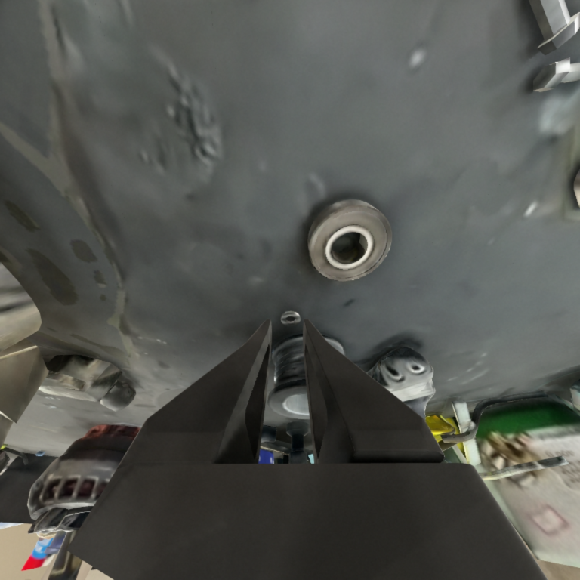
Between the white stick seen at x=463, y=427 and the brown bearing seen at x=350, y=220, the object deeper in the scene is the white stick.
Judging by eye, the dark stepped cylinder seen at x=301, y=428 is 24.0 cm from the camera.
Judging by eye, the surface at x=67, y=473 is 21.7 cm from the camera.
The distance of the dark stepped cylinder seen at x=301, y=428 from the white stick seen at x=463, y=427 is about 17.9 cm.
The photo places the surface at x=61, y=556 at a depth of 33.4 cm.
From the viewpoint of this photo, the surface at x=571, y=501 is 15.4 cm away.
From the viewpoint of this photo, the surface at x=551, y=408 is 18.0 cm away.
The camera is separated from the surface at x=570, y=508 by 15.3 cm.
